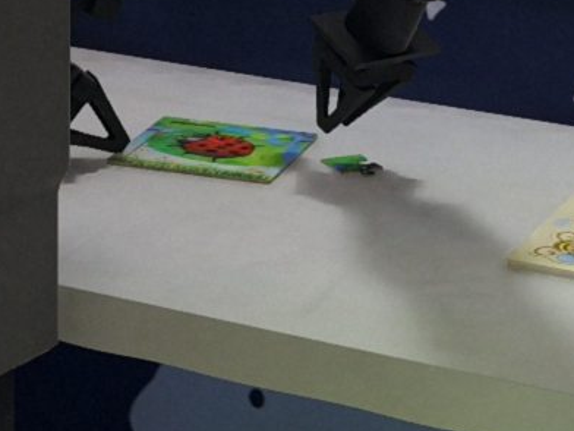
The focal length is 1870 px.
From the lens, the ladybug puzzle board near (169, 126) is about one hundred seventy-two centimetres away.
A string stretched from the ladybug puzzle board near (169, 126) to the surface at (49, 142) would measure fifty-five centimetres.
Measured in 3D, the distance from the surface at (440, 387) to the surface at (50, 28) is thirty-five centimetres.
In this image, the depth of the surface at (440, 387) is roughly one hundred twenty-four centimetres.
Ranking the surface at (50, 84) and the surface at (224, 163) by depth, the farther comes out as the surface at (224, 163).
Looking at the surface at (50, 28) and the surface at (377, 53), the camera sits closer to the surface at (50, 28).
